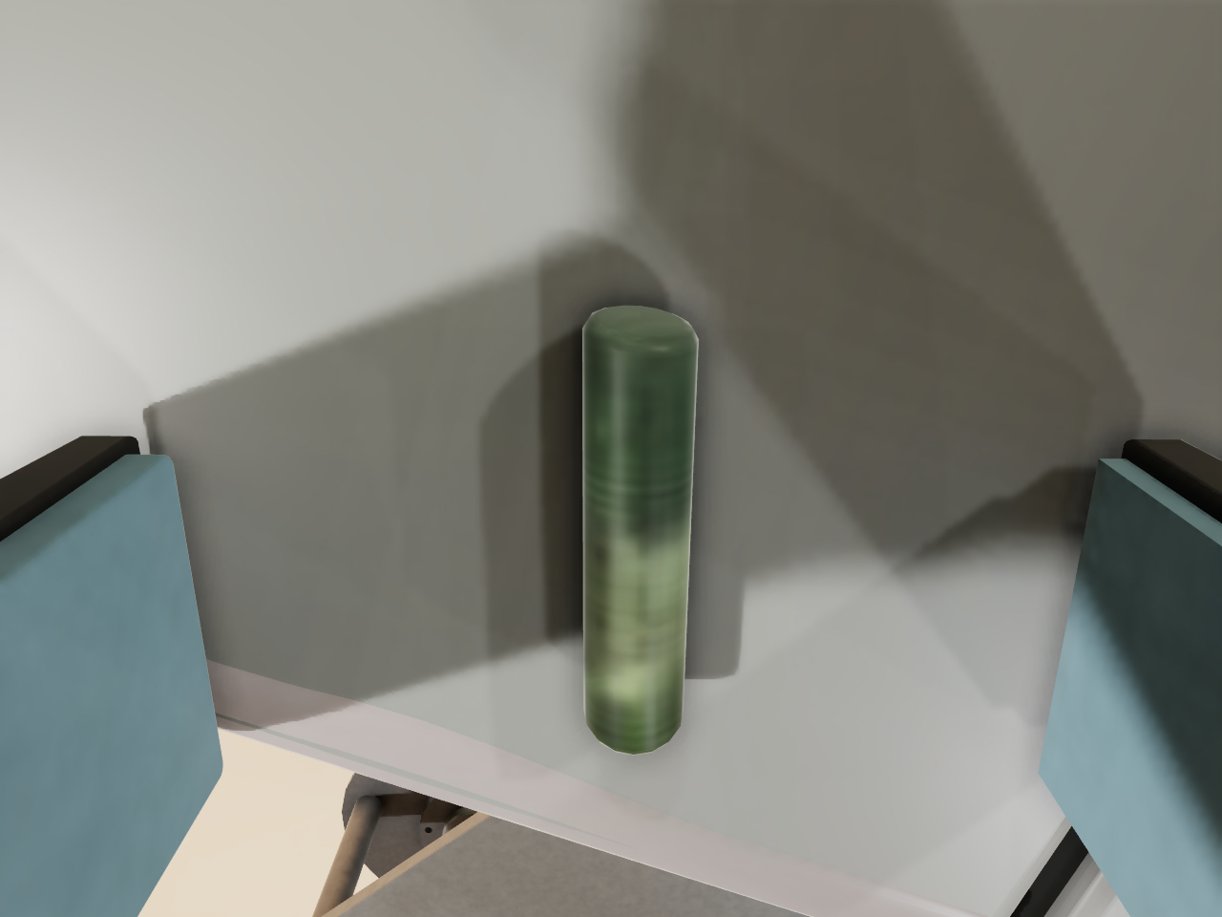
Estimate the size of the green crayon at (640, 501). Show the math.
True span ≈ 3.5 cm
Opposite edges: (640, 305), (640, 754)
Span in the image = 754 - 305 = 449 px
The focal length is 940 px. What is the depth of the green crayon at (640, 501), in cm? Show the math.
Distance = focal length × true span / span in the image = 940 × 3.5 / 449 = 7.3 cm
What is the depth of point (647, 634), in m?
0.07
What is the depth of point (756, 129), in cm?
6.5
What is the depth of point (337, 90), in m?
0.07
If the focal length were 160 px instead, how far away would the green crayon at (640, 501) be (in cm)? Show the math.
Distance = focal length × true span / span in the image = 160 × 3.5 / 449 = 1.2 cm
